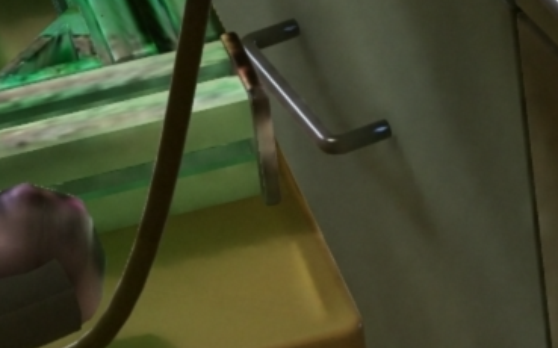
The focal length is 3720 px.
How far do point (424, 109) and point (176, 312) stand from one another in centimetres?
48.9

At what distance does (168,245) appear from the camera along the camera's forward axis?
1137 millimetres

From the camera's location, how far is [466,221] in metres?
1.579

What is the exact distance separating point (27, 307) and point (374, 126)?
0.589 meters

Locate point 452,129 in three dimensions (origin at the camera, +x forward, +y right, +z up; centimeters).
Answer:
(155.6, 7.3, 1.9)

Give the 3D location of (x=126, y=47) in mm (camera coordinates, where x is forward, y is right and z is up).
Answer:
(1154, -47, 39)

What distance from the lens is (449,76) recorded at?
1537 millimetres

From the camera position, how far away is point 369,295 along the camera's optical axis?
175.0 centimetres

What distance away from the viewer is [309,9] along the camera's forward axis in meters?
1.690

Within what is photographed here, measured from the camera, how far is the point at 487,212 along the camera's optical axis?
1.549 m

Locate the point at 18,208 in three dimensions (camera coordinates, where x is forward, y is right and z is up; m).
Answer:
(1.068, -0.075, -0.010)

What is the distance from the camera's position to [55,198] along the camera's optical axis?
3.523 feet

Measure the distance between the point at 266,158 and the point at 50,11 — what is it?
0.153 meters

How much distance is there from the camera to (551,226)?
1.482 m

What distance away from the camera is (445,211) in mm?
1602
